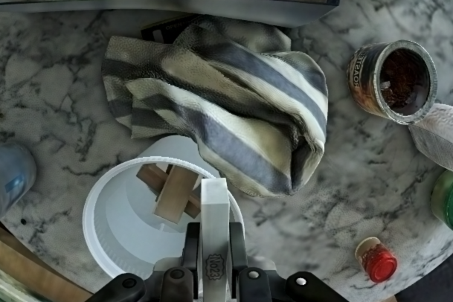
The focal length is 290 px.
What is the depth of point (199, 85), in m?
0.236
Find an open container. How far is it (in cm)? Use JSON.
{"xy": [370, 100], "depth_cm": 24.9}
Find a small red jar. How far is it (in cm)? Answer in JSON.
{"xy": [361, 255], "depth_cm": 35.3}
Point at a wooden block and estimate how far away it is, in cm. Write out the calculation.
Location: (213, 244)
Endpoints: (201, 246), (228, 246)
Size in pixels = 228 − 201 = 27 px
Physical size ≈ 1.3 cm
Depth = focal length × physical size ÷ size in pixels = 290 × 1.3 ÷ 27 = 14.0 cm
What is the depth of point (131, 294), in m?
0.099
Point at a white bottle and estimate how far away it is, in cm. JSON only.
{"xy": [434, 137], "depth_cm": 25.2}
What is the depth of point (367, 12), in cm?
25.1
